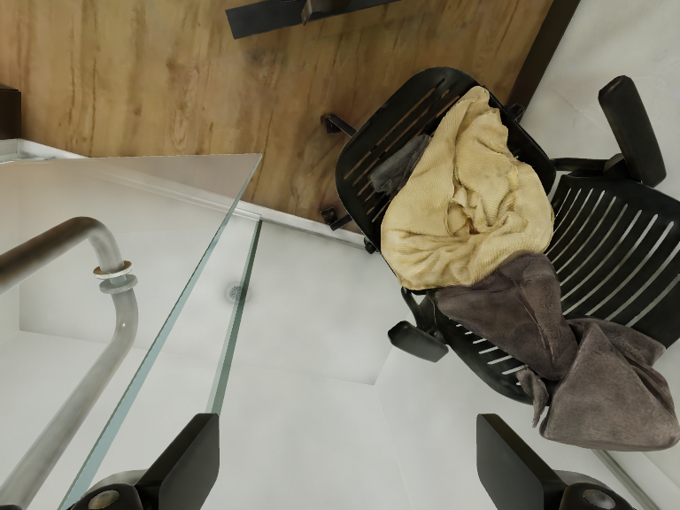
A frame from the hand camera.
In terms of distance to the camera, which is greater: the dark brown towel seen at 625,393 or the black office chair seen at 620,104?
black office chair
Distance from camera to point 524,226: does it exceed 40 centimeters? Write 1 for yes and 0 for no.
1
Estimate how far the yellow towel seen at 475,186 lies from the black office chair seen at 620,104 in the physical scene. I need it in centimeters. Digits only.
27.6
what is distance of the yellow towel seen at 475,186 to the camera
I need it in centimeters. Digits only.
75.4
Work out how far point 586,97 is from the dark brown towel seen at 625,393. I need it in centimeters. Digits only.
82.1
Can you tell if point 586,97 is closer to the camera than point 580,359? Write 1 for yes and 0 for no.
0
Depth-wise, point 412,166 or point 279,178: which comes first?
point 412,166
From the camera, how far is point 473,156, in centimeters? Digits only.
75.0
